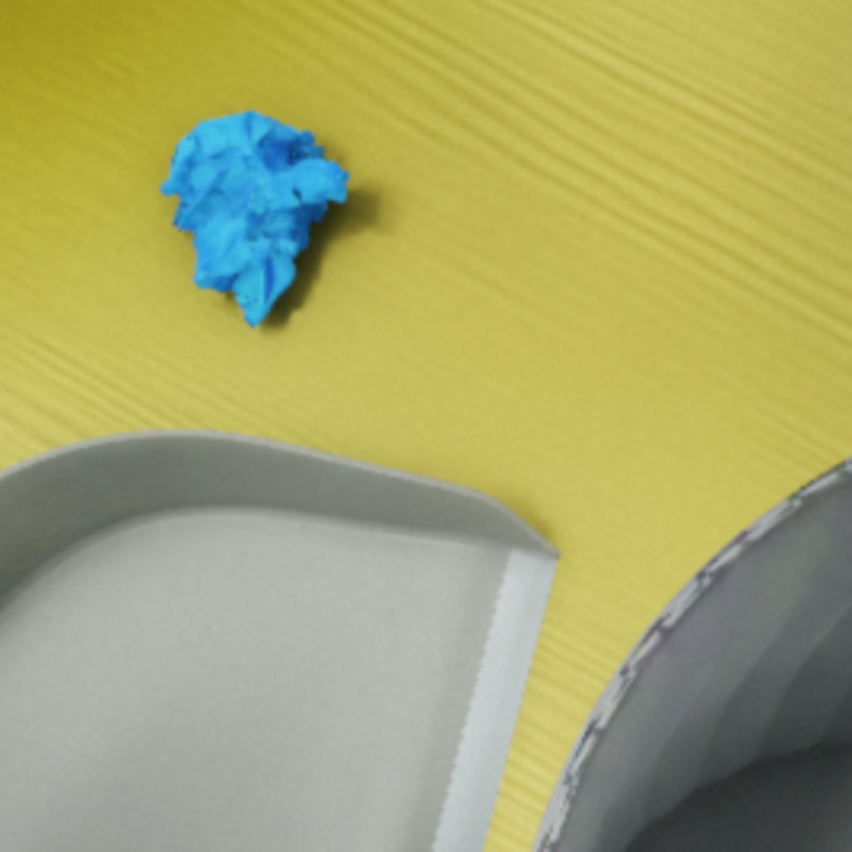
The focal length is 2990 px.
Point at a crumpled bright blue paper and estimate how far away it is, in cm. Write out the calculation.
Position in the image: (246, 240)
Edge pixels: (194, 270), (295, 127)
Apparent size = √((295 − 194)² + (270 − 127)²) = 175 px
True size ≈ 4.4 cm
Depth = focal length × true size / apparent size = 2990 × 4.4 / 175 = 75.2 cm
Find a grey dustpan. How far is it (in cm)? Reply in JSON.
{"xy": [33, 777], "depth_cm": 74.3}
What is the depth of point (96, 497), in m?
0.74
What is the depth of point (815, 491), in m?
0.50
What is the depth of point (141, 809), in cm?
74.0
